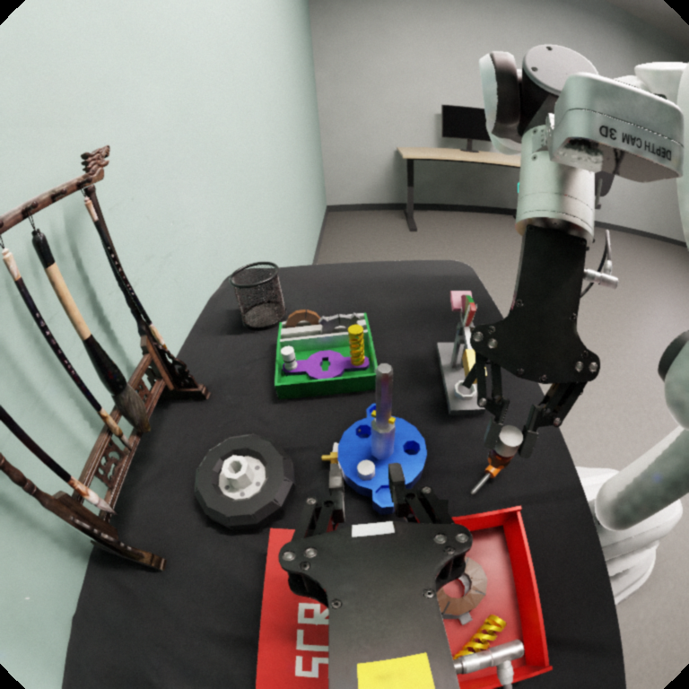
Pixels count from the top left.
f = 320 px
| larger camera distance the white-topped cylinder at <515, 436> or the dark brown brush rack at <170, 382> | The dark brown brush rack. |
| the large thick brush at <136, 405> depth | 31 centimeters. |
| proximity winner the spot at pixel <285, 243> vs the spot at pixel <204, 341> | The spot at pixel <204, 341>. |
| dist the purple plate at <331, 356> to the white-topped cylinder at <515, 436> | 31 centimeters. |
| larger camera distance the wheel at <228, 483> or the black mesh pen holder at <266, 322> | The black mesh pen holder. |
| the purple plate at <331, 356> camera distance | 47 centimeters. |
